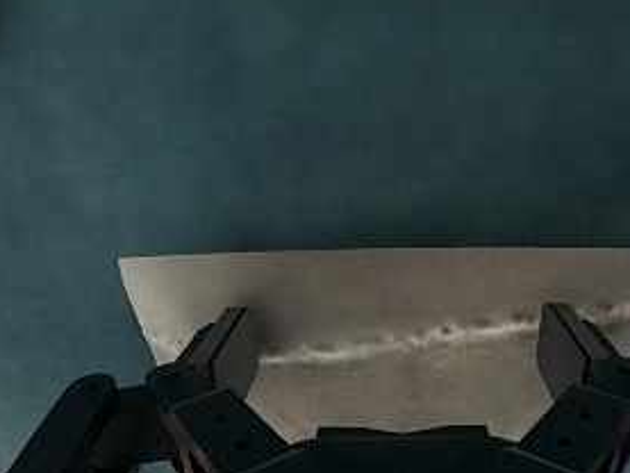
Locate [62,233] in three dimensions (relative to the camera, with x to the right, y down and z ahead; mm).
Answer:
(-81, -3, 151)

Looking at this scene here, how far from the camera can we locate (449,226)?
0.450ft

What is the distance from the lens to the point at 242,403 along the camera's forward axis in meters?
0.086

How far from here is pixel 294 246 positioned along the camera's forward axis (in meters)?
0.146

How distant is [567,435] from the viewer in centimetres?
6.8

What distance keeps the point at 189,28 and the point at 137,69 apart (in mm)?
17

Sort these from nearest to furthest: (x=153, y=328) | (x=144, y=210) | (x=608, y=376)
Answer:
(x=608, y=376)
(x=144, y=210)
(x=153, y=328)

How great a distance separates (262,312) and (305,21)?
8.4 centimetres

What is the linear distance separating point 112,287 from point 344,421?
9.1 centimetres

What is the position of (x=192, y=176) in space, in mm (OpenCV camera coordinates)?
(-33, -17, 136)

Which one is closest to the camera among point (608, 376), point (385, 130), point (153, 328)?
point (608, 376)

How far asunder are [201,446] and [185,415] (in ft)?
0.034

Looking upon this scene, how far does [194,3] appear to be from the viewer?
109mm

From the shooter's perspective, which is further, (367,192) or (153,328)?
(153,328)

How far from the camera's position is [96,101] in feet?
0.410

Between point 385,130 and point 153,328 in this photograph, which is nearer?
point 385,130

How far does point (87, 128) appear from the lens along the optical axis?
0.426ft

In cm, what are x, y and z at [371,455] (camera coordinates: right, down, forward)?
(0.9, 3.6, 7.8)

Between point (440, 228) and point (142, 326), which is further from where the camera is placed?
point (142, 326)

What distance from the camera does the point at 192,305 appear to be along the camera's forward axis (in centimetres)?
15.5

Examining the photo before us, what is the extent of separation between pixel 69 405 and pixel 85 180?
0.225ft

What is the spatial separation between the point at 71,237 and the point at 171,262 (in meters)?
0.035

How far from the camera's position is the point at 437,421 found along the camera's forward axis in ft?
0.532
